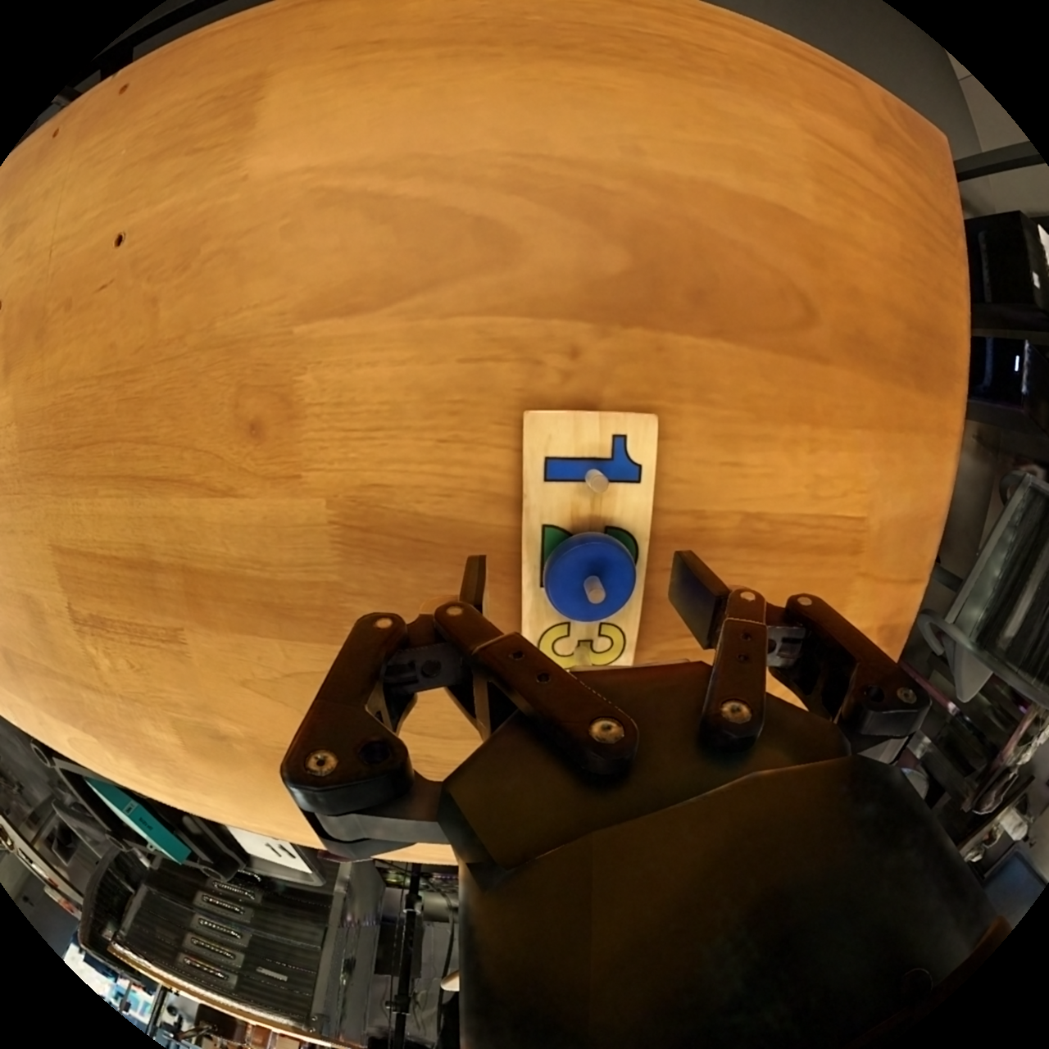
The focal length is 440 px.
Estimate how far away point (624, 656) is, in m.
0.198
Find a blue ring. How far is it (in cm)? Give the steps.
Location: (564, 581)
Opposite edges: (543, 577), (636, 577)
Size in pixels = 636 - 543 = 93 px
Actual size ≈ 3.8 cm
Depth = focal length × actual size / size in pixels = 440 × 3.8 / 93 = 18.0 cm
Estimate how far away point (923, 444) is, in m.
0.185
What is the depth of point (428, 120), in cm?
12.7
